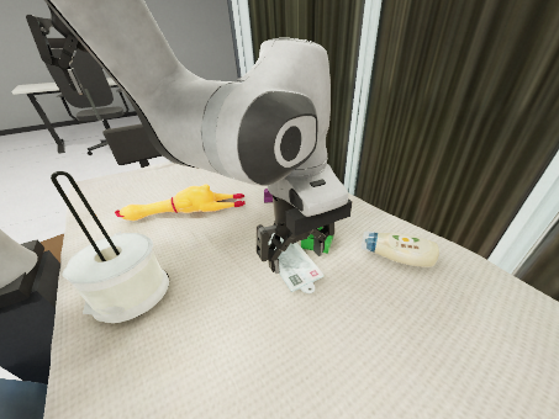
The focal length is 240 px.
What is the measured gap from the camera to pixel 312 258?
0.52 metres

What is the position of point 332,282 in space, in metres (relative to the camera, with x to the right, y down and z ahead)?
(0.106, 0.148, 0.463)

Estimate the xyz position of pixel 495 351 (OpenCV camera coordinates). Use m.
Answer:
(0.326, 0.217, 0.331)

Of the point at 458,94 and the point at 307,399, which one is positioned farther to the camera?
the point at 458,94

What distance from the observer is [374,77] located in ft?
2.75

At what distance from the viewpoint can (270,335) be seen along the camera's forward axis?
1.254ft

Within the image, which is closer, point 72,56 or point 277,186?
point 277,186

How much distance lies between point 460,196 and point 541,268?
27.4cm

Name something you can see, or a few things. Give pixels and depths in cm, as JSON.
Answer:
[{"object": "cream mayonnaise bottle", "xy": [397, 250], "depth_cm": 47.3}, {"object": "orange rubber chicken", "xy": [189, 199], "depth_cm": 66.9}, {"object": "white toilet paper roll", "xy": [106, 288], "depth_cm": 38.5}, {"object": "black toilet paper stand", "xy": [54, 183], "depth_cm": 34.0}]

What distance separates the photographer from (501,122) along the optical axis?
0.59 m

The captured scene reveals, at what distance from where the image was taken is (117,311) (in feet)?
1.32

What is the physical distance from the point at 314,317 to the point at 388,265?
0.20 m

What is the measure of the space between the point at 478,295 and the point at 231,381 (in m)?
0.45

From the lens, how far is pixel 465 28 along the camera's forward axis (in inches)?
23.54

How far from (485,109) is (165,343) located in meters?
0.88

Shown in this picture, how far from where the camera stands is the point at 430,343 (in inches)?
13.77

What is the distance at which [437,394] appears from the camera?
29.3 centimetres
